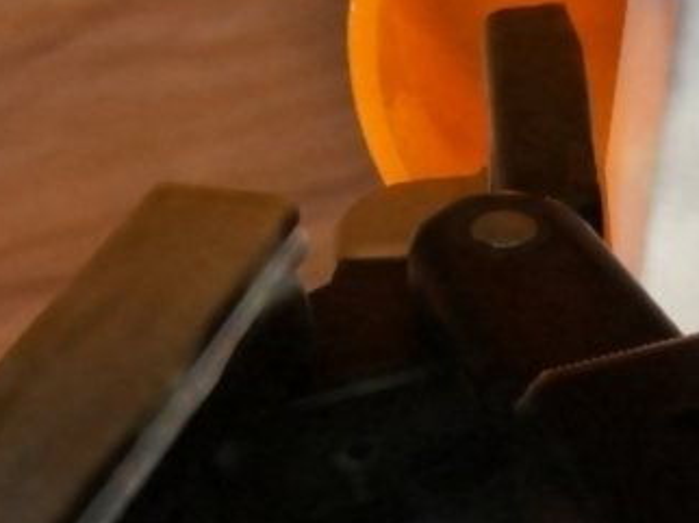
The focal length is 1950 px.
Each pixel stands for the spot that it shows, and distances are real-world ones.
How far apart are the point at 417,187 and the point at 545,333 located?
0.100 ft

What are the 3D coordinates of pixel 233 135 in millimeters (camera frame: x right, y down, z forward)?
(-14, -15, 233)

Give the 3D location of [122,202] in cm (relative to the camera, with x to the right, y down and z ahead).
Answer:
(-2.8, -0.7, 24.0)

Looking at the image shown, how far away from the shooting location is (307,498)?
0.12 m

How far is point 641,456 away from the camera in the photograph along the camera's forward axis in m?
0.10

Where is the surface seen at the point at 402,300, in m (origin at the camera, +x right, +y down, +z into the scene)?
(0.003, 0.003, 0.128)

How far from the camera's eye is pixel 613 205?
0.711ft

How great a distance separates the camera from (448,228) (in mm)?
125

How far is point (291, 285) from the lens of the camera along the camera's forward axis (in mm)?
119

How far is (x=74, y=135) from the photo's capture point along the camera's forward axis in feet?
0.77

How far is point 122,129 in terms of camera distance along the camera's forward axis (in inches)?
9.17

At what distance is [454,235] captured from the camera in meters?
0.12

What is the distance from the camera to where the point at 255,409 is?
0.12m
